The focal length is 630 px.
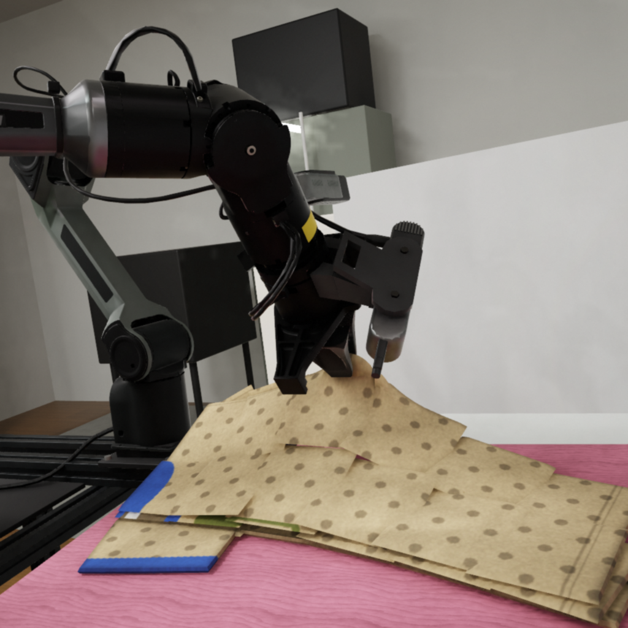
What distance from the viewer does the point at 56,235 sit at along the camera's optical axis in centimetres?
81.0

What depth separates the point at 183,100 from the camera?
378mm

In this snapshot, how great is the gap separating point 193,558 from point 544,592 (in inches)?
9.06

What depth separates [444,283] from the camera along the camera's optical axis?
3.936 ft

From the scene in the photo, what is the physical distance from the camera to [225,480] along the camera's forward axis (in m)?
0.520

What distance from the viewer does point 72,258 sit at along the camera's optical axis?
0.803 meters

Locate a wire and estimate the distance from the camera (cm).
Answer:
[27,482], 82.5 cm

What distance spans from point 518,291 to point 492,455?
640 mm

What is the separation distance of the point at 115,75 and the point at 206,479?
0.326m

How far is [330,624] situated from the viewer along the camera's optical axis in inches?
13.86

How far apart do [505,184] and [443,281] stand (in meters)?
0.221

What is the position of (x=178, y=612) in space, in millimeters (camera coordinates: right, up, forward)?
(-83, -182, 381)

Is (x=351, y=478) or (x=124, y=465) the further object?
(x=124, y=465)

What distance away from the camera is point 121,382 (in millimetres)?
799

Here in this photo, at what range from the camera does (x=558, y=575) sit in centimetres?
35.0

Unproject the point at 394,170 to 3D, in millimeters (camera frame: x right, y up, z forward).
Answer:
(160, 284, 1242)

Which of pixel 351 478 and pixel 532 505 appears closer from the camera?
pixel 532 505

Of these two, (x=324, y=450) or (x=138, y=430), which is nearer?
(x=324, y=450)
